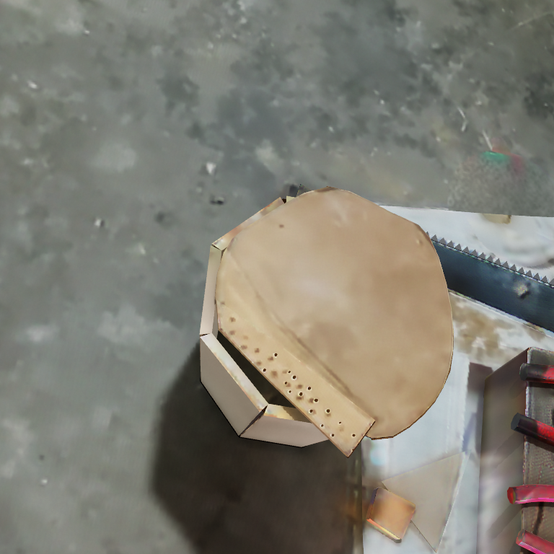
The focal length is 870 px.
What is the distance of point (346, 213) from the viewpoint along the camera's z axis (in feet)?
1.90

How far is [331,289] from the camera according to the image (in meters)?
0.56

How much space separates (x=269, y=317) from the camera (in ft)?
1.78

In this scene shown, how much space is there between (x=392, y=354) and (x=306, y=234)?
95 millimetres

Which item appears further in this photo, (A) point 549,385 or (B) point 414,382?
(A) point 549,385

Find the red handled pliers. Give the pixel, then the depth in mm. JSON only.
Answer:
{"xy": [524, 494], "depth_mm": 657}

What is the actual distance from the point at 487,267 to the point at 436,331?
0.29m

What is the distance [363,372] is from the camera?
543mm

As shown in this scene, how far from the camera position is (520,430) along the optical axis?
0.68m

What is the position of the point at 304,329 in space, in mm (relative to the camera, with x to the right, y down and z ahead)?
(17, 33, 545)

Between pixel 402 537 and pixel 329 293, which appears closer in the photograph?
pixel 329 293

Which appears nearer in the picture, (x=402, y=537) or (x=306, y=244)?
(x=306, y=244)

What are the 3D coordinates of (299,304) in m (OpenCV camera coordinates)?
(0.014, 0.017, 0.550)

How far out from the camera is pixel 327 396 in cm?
53.0

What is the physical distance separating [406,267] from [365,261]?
2.8 cm

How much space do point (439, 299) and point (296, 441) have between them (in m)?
0.19

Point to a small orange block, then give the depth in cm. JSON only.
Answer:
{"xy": [381, 506], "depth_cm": 72.4}

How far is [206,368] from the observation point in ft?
2.07

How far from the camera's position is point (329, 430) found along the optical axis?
52.0cm
